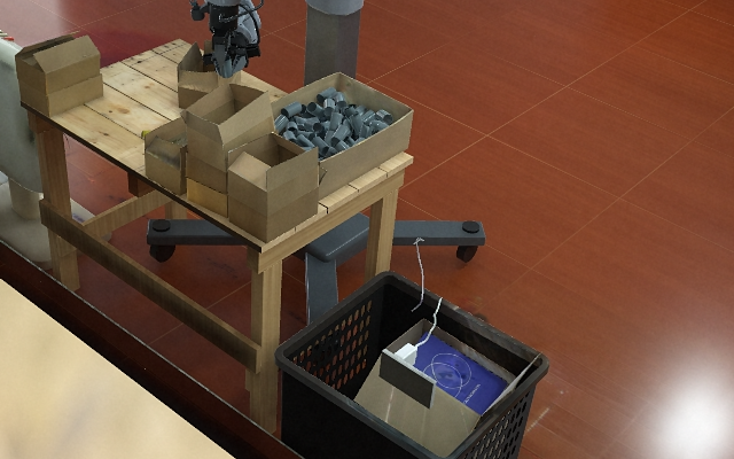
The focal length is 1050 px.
Q: Depth estimate for the surface at <157, 372>, please. Use centimeters.
A: About 289 centimetres from the camera.
Q: Depth estimate for the empty cardboard box at <284, 170>, please. Use centimeters.
A: About 227 centimetres from the camera.
Q: Depth estimate for the carton at <280, 222>, please. Use centimeters.
A: About 234 centimetres from the camera.
